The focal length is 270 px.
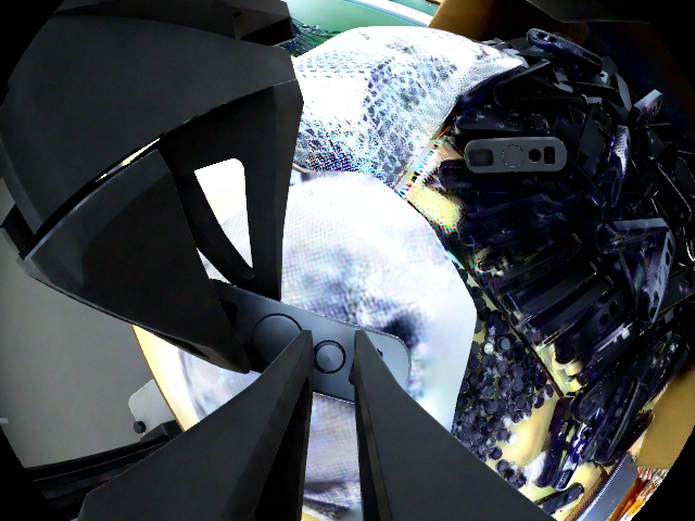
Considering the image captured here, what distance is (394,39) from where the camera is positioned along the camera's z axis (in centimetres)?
21.4

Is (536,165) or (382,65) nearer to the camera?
(536,165)

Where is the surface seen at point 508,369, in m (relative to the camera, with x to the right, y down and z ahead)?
(0.131, 0.089, 0.176)

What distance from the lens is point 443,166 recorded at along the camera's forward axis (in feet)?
0.71

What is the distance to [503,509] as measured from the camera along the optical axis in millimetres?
17

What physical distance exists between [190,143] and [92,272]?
59 millimetres

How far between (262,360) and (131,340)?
47.40 inches

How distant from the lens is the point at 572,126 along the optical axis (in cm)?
15.9

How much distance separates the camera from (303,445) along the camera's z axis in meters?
0.06

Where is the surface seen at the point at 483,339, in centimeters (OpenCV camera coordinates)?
(11.1, 6.4, 19.0)

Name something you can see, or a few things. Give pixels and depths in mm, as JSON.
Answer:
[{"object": "grey housing", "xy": [484, 151], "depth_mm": 188}]

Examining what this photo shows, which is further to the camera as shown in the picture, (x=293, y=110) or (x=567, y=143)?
(x=567, y=143)

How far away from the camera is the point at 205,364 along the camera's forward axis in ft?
0.42

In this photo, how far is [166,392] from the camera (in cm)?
16.7

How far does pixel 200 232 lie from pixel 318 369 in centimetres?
6.4

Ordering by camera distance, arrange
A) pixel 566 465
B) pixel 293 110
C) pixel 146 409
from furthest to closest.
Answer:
pixel 146 409 > pixel 566 465 > pixel 293 110

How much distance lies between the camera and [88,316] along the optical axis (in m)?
0.85

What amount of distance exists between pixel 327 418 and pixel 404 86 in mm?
259
